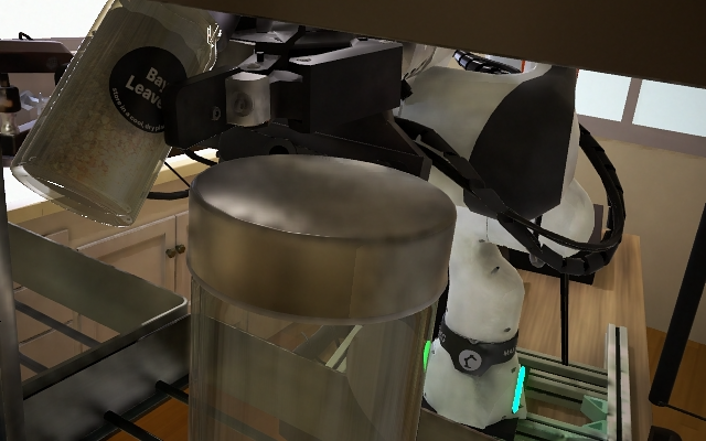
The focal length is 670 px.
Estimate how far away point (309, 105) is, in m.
0.251
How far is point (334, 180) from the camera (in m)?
0.117
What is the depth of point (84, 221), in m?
1.873
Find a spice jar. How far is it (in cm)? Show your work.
Pixel: (92, 128)
Edge pixels: (64, 73), (164, 124)
Size in pixels = √((164 - 64)² + (124 - 73)²) = 112 px
Physical size ≈ 3.6 cm
Distance = focal length · physical size / size in pixels = 670 · 3.6 / 112 = 21.5 cm
